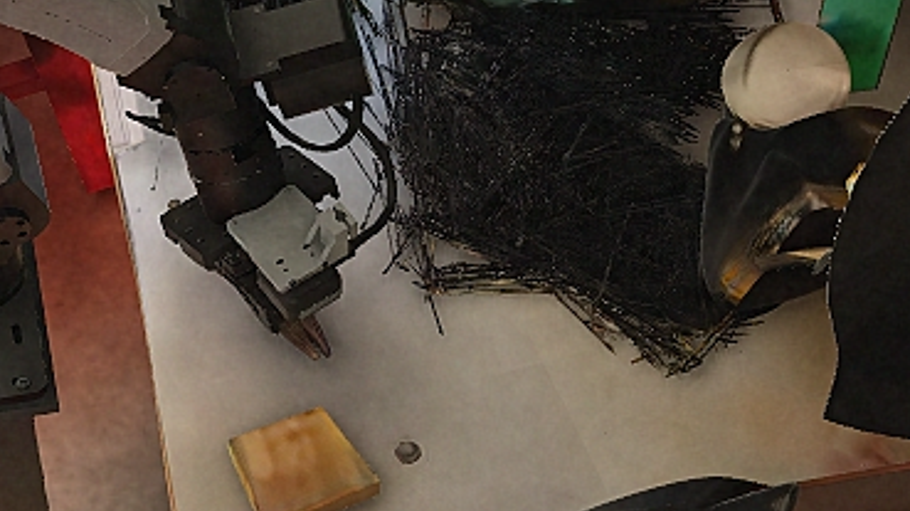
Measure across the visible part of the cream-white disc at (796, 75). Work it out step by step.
Physical size ≈ 8.4 cm
Edges: (723, 75), (850, 75)
Size in pixels = 850 − 723 = 127 px
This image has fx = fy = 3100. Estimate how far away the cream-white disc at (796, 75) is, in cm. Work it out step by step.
Distance from the camera = focal length × physical size / size in pixels = 3100 × 8.4 / 127 = 205.0 cm
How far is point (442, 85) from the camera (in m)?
2.137
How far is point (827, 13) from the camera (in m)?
2.066
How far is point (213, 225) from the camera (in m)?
1.968
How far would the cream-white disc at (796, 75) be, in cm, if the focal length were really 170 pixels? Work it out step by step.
Distance from the camera = focal length × physical size / size in pixels = 170 × 8.4 / 127 = 11.2 cm
